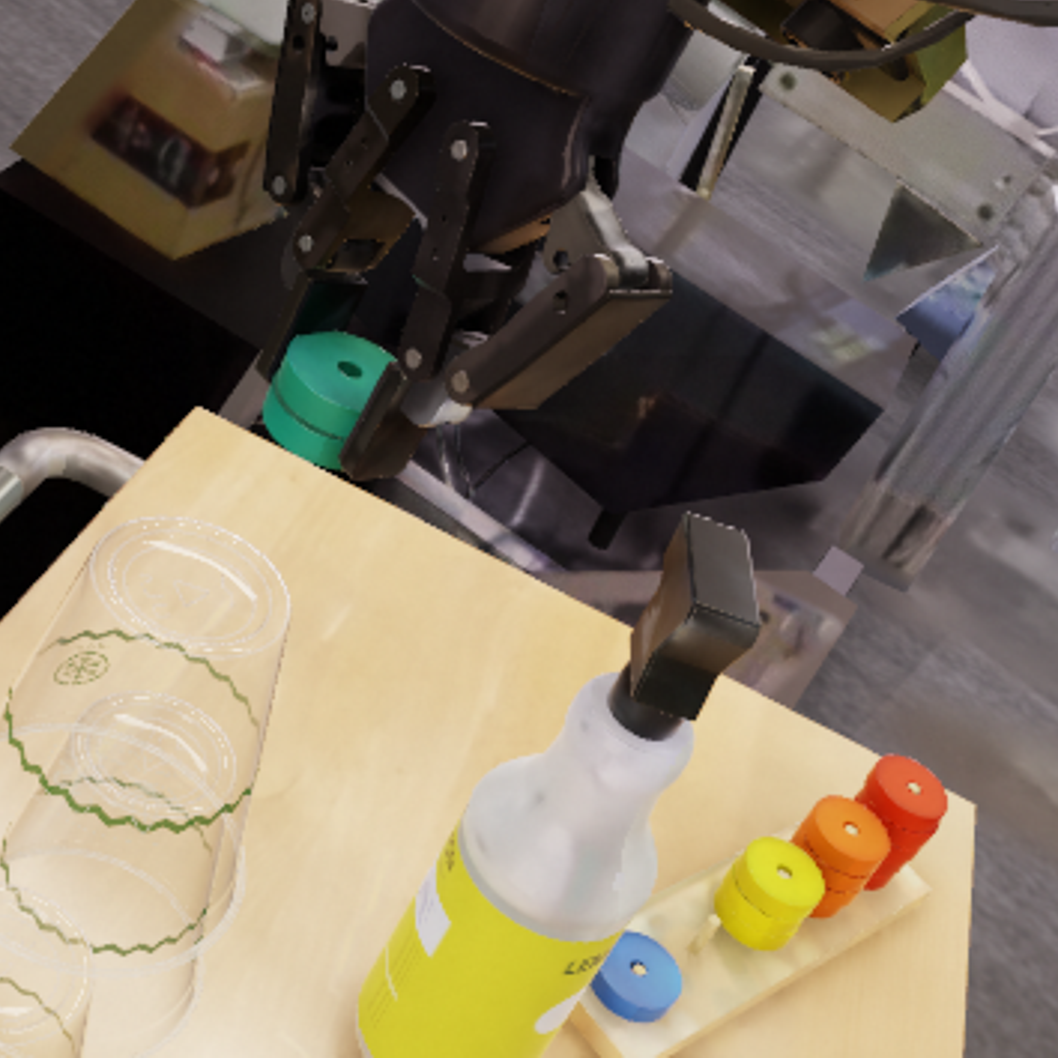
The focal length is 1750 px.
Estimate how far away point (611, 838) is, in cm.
55.8
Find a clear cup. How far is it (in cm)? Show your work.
Pixel: (168, 733)
Opposite edges: (16, 955), (274, 565)
Apparent size = sqrt((274 - 16)^2 + (955 - 565)^2) = 468 px
True size: about 13.0 cm
Distance = focal length * true size / apparent size = 1750 * 13.0 / 468 = 48.6 cm
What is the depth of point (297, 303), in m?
0.484
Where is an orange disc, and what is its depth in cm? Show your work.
Pixel: (853, 862)
Opposite edges: (811, 809), (881, 861)
Apparent size = sqrt((881 - 811)^2 + (861 - 809)^2) = 87 px
True size: about 3.6 cm
Distance = focal length * true size / apparent size = 1750 * 3.6 / 87 = 72.4 cm
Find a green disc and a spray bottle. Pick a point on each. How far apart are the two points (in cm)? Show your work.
Green disc: pixel (285, 422), depth: about 48.0 cm
Spray bottle: pixel (521, 948), depth: about 56.9 cm
Difference in the image plane: about 17.8 cm
Depth difference = 56.9 - 48.0 = 8.9 cm
Straight-line distance = sqrt(difference in the image plane^2 + depth difference^2) = sqrt(17.8^2 + 8.9^2) = 19.9 cm
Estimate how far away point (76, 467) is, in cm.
87.6
